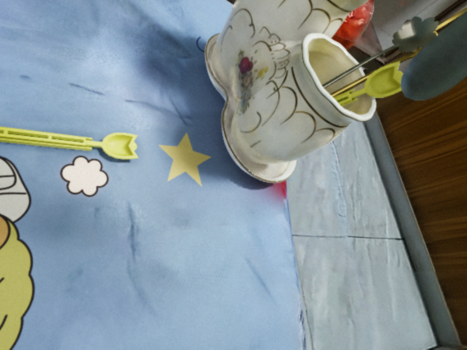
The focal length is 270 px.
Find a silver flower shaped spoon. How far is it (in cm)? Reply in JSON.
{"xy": [416, 29], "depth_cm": 22.4}
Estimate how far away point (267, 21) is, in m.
0.228
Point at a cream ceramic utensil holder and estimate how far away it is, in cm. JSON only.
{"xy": [282, 109], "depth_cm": 21.6}
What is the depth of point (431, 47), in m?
0.108
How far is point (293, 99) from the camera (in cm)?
20.9
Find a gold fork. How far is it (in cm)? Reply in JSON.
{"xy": [349, 86], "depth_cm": 23.8}
